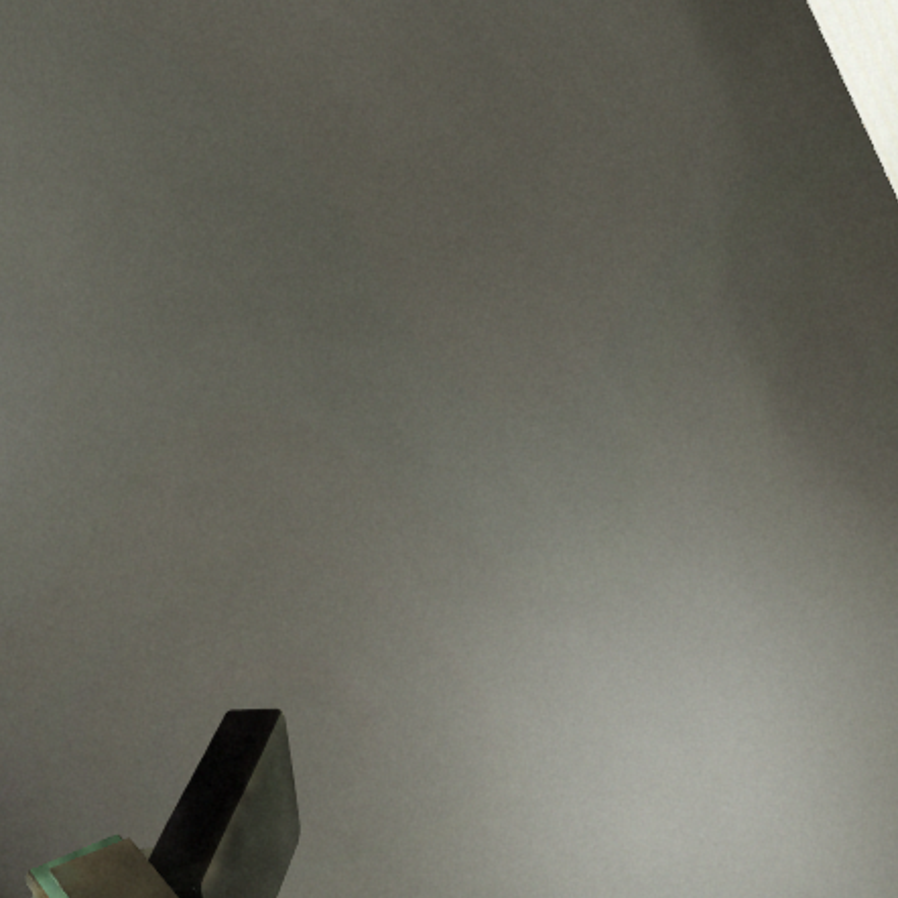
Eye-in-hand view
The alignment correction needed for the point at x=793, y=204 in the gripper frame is four centimetres to the right and four centimetres up.
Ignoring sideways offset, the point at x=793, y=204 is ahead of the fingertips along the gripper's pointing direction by sixteen centimetres.
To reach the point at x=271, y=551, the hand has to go left.
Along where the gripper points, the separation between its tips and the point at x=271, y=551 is sixteen centimetres.
